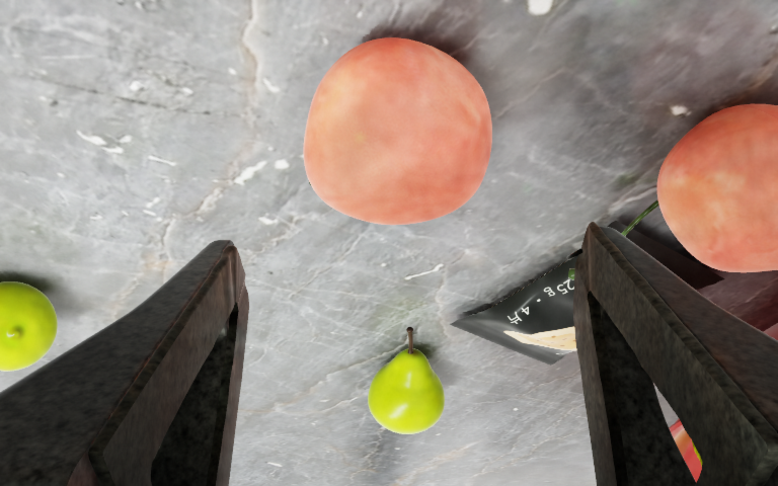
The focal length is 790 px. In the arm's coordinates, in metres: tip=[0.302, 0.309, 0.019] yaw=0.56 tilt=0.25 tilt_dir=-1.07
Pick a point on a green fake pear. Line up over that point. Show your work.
Green fake pear: at (390, 396)
Spot straight below the gripper: (410, 156)
Offset right in the image ~ -0.004 m
Offset up in the image ~ -0.158 m
Image right, in the arm's axes = (cos(yaw), sin(yaw)) = (cos(0.56), sin(0.56)) = (0.847, 0.531)
Image up, in the arm's axes = (-sin(yaw), cos(yaw)) = (-0.531, 0.847)
Move = offset right * image right + offset up * image up = -0.004 * (0.847, 0.531) + (-0.158) * (-0.531, 0.847) = (0.081, -0.136) m
New position = tip + move = (0.302, 0.309) + (0.081, -0.136) = (0.383, 0.173) m
Distance to move = sqrt(0.081**2 + (-0.136)**2) = 0.158 m
Lined up already (within 0.02 m)? 0.158 >= 0.02, so no
